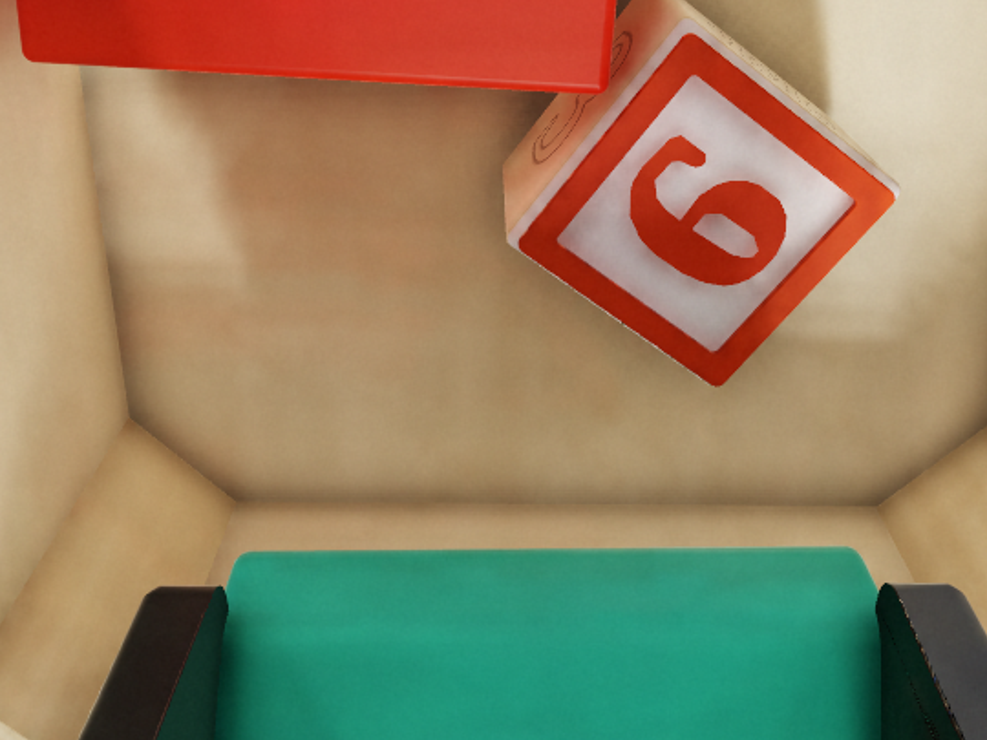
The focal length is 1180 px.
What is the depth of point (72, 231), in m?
0.146
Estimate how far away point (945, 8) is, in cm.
14.5
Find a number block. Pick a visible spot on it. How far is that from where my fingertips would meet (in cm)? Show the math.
Where the fingertips would meet: at (553, 648), depth ≈ 11.1 cm
Number block: at (697, 238), depth ≈ 12.6 cm
Ahead = object depth - fingertip depth = 12.6 - 11.1 = 1.5 cm
Right of the fingertips ≈ 1.6 cm
Down from the fingertips ≈ -4.0 cm
Straight-line distance = √(ahead² + right² + down²) = √(1.5² + 1.6² + (-4.0)²) = 4.6 cm
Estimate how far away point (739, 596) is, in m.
0.107
